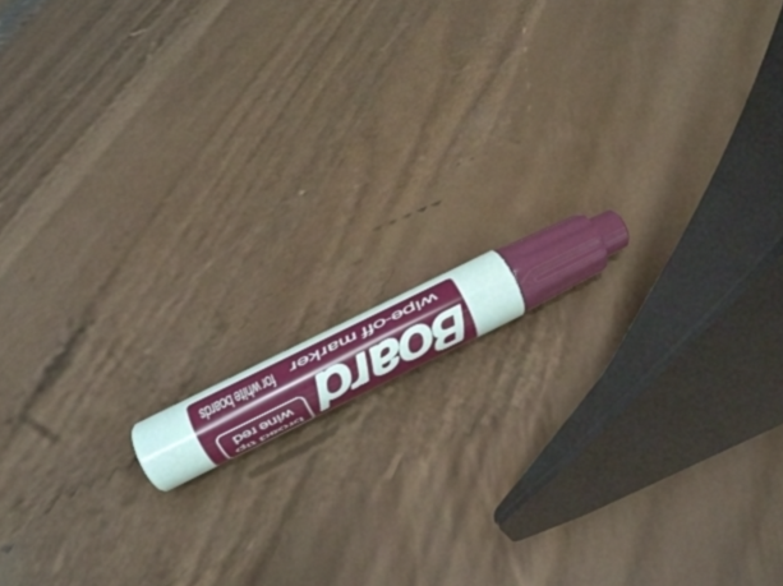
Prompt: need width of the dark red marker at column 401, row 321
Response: 0.017 metres

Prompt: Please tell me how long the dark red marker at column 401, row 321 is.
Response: Approximately 0.091 metres.

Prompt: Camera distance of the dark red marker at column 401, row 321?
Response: 0.168 metres from the camera.

